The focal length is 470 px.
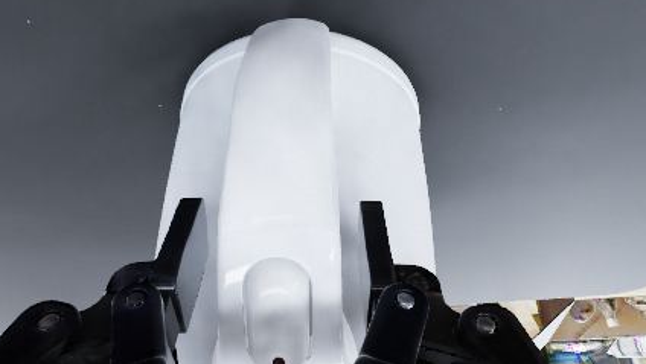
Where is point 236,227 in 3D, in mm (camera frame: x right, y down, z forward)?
(-21, 11, 114)

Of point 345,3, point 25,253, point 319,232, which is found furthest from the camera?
point 25,253

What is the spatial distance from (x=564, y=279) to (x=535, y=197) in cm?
19.2

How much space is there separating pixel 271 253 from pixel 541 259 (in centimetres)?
41.1

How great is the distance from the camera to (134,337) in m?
0.10

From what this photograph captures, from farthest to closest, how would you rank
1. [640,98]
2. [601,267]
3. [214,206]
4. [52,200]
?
[601,267] > [52,200] > [640,98] > [214,206]

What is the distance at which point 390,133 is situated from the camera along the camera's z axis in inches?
8.15

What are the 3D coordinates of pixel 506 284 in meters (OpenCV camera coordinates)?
(0.196, 0.109, 0.511)

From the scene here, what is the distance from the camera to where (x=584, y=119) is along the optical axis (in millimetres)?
281

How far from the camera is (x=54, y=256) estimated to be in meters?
0.45

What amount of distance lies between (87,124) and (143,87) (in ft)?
0.18

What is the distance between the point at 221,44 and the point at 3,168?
201 millimetres

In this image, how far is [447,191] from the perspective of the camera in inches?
13.76

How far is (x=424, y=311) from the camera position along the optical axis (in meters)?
0.11

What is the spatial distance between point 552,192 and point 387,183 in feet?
0.71

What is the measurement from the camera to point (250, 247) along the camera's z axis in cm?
11.4

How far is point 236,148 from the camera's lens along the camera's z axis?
0.12 meters

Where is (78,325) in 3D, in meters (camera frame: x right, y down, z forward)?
(-0.057, 0.033, 0.110)

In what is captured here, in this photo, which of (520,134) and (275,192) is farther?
(520,134)

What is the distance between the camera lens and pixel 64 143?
30.0 centimetres

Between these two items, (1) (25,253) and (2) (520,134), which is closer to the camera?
(2) (520,134)

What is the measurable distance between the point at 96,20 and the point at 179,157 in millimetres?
77

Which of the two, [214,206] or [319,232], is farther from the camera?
[214,206]
